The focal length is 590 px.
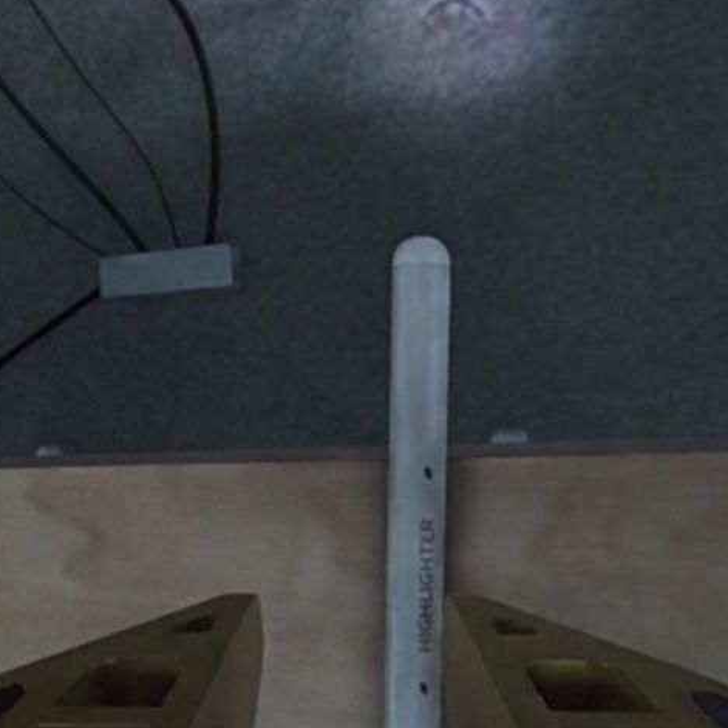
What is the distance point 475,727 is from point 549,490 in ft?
0.22

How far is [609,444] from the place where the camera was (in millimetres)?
144

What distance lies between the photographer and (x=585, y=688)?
69 mm

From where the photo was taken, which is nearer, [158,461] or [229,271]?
[158,461]

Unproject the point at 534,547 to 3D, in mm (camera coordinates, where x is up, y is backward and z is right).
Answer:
(-41, -131, 38)

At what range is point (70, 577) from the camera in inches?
5.97

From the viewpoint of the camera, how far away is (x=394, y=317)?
0.416ft

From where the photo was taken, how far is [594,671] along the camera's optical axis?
6.8 cm

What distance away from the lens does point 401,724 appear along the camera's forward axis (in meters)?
0.12

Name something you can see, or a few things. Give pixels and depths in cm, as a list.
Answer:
- white marker (408, 300): 12.5 cm

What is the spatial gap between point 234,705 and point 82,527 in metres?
0.10

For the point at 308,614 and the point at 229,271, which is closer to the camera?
the point at 308,614

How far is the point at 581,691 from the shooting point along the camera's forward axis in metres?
0.07

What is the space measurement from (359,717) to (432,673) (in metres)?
0.03

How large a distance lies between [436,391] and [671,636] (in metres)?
0.07

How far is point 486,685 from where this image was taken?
0.07m

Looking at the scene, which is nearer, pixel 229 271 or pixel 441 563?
pixel 441 563

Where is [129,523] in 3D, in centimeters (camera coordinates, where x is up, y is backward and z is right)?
(-4.2, -14.9, -6.2)
